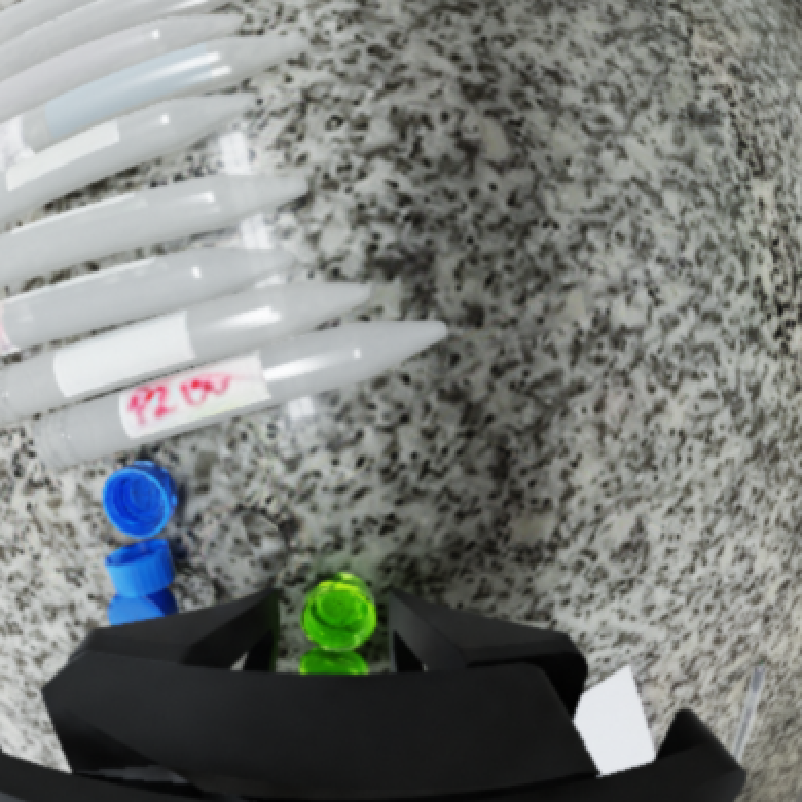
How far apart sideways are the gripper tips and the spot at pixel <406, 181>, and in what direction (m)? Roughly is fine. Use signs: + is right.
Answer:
0.02
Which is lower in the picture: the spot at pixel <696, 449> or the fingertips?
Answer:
the fingertips
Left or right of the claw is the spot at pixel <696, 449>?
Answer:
right
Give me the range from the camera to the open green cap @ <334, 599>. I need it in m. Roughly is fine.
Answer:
0.14
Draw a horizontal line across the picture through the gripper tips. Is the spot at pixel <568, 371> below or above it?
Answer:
above
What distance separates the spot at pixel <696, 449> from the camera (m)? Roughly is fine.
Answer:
0.14
